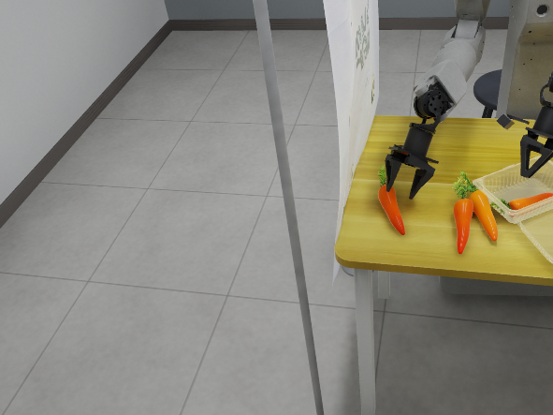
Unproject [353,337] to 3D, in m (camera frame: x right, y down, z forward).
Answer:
(0.268, 0.454, 1.990)

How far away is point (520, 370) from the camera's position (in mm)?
1806

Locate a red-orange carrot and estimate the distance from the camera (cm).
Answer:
(464, 220), 125.3 cm

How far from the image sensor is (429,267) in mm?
1210

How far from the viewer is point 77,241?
2574 millimetres

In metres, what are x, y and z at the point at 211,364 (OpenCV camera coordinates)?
(-0.221, 0.541, 1.984)

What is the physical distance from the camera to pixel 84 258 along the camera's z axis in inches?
97.78

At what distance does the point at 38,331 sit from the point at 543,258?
5.952 ft

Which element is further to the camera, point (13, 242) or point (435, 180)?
point (13, 242)

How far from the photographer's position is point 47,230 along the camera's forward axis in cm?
265.6

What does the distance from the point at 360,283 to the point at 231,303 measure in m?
0.920

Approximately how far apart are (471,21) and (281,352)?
1219 mm

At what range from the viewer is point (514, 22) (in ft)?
5.009

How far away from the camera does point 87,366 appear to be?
204.9 cm

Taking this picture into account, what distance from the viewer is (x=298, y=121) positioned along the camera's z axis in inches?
122.08

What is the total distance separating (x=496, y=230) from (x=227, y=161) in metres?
1.833

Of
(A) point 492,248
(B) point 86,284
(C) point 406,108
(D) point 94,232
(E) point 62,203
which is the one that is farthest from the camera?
(C) point 406,108

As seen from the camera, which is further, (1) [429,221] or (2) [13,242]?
(2) [13,242]
